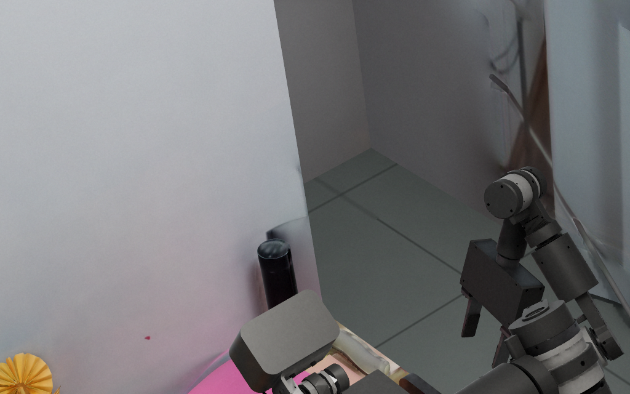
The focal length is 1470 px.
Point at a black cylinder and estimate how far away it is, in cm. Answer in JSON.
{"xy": [277, 293], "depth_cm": 255.8}
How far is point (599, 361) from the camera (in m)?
2.137
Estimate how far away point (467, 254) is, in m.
2.423
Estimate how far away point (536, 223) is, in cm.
226.3
